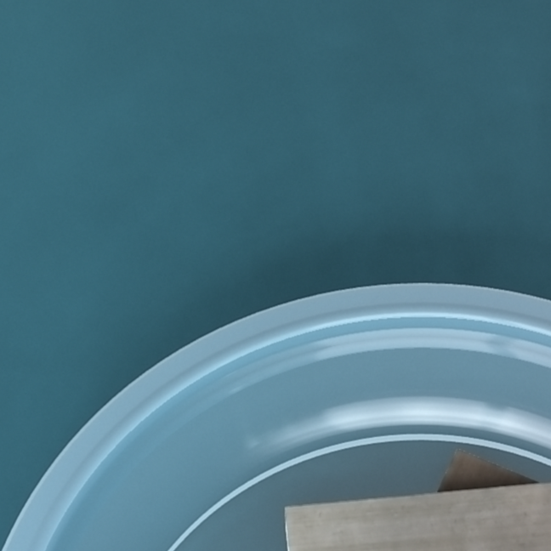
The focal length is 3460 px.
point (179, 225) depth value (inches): 38.4
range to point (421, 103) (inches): 39.0
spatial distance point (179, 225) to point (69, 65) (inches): 2.4
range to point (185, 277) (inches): 38.1
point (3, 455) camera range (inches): 37.2
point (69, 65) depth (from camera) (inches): 39.4
